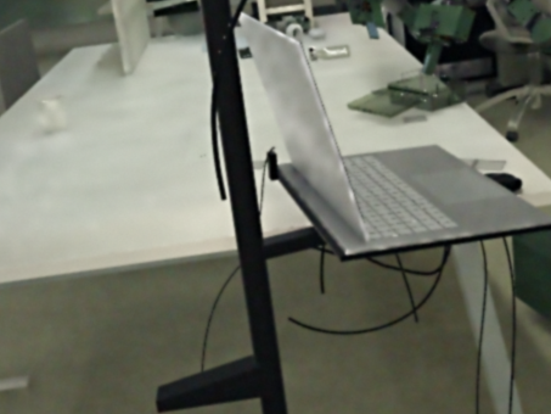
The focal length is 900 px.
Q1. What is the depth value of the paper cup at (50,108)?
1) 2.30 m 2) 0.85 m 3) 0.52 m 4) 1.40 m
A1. 1

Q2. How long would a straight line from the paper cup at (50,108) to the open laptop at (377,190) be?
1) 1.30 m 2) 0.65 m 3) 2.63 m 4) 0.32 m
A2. 1

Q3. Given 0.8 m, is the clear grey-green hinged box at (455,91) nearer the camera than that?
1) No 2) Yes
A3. 1

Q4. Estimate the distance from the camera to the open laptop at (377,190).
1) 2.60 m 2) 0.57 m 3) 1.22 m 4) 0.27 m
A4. 3

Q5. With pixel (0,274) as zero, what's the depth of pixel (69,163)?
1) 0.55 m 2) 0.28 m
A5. 1

